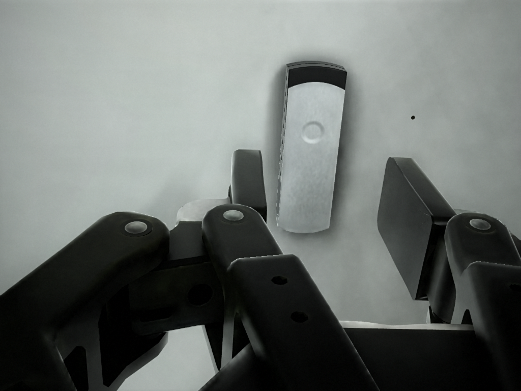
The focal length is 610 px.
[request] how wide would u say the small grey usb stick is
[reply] 0.018 meters
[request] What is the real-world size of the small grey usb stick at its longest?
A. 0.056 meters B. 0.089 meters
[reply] A.
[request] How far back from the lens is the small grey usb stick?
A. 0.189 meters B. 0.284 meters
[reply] A.
